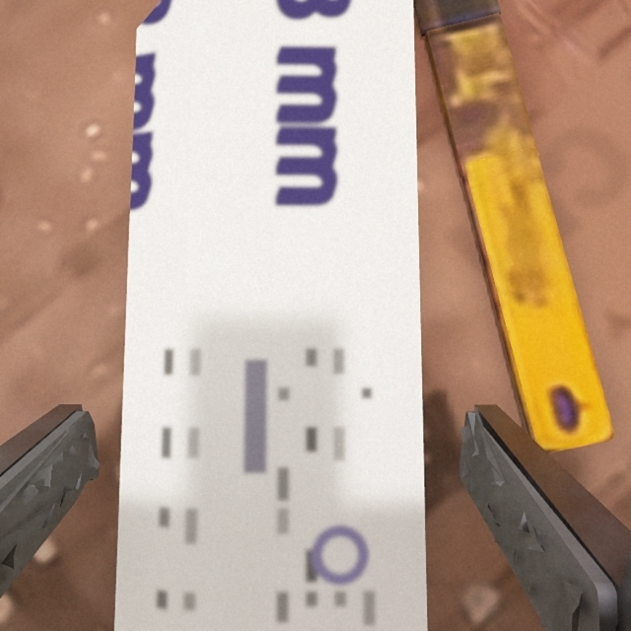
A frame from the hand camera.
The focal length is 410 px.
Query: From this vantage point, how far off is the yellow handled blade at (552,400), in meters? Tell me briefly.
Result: The distance between the lens and the yellow handled blade at (552,400) is 0.106m.
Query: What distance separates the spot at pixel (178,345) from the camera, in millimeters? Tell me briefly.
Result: The range from the camera to the spot at pixel (178,345) is 74mm.
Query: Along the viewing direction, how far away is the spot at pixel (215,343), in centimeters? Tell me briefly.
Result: From the viewpoint of this photo, the spot at pixel (215,343) is 7.4cm away.
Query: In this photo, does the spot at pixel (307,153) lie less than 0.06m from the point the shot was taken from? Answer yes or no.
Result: No.
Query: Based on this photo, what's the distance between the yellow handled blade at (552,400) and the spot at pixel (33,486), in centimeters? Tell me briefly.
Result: Between the yellow handled blade at (552,400) and the spot at pixel (33,486), the distance is 11.3cm.
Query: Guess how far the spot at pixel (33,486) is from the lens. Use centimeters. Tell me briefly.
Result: From the viewpoint of this photo, the spot at pixel (33,486) is 6.2cm away.
